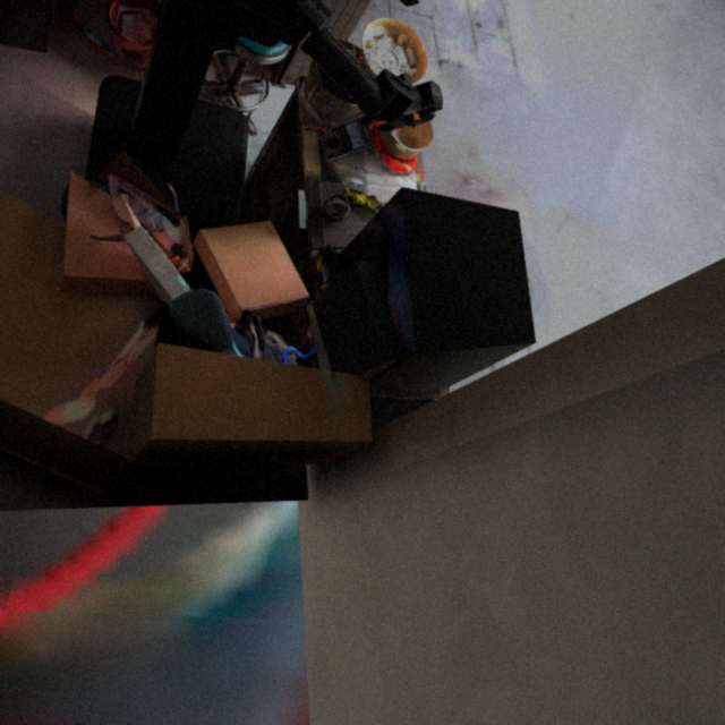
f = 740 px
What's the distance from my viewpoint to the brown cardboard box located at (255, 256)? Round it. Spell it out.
Two hundred forty-one centimetres
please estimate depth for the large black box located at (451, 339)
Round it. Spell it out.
Two hundred five centimetres
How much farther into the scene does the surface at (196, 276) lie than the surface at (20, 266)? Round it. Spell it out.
Thirty-four centimetres
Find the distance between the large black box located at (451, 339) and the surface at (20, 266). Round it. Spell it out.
One hundred thirty centimetres
